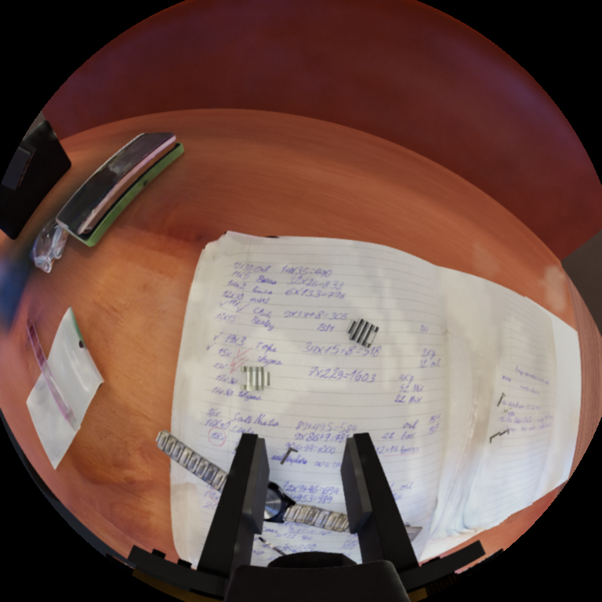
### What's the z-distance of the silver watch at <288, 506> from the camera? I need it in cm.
Around 8.5 cm.

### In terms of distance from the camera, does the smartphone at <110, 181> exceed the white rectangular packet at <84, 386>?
yes

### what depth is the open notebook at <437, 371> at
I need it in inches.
Roughly 4.6 in.

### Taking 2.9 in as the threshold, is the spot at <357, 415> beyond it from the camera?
yes

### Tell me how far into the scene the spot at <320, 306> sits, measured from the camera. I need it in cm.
That's 12.9 cm.

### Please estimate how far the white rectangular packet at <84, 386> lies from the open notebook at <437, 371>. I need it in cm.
It's about 24.6 cm.

